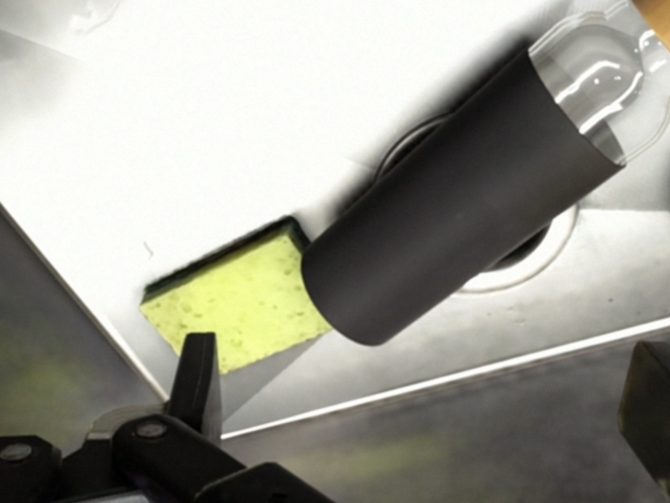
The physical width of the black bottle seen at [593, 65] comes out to 69 millimetres.
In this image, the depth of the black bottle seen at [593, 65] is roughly 316 millimetres.
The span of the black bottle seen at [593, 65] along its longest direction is 200 millimetres.
